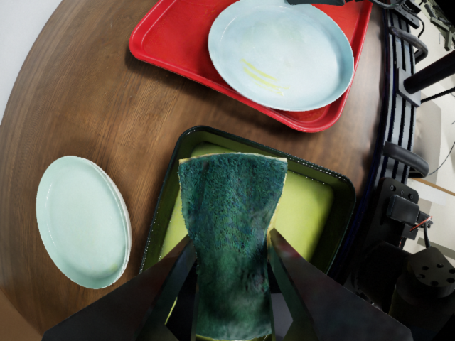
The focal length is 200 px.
To center on the light blue plate at pixel [298, 40], the arm must translate right.
Only counting the approach direction, the light blue plate at pixel [298, 40] is forward of the fingertip plane by 20.3 cm.
From the hand camera's perspective, the light blue plate at pixel [298, 40] is offset from the gripper centerline by 13.4 cm up.
